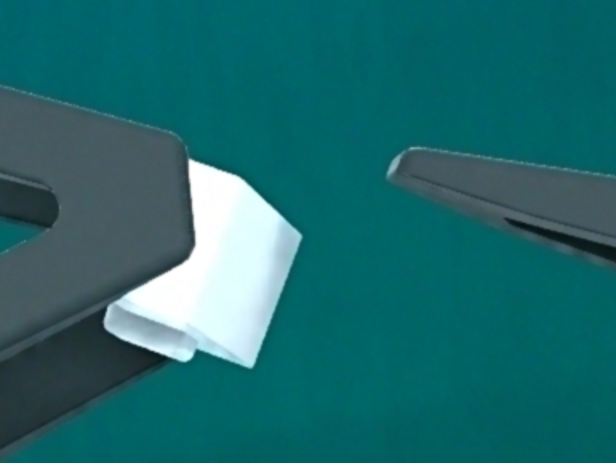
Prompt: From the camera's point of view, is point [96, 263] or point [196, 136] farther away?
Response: point [196, 136]

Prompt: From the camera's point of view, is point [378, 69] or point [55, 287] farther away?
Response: point [378, 69]

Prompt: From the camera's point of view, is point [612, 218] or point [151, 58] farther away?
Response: point [151, 58]

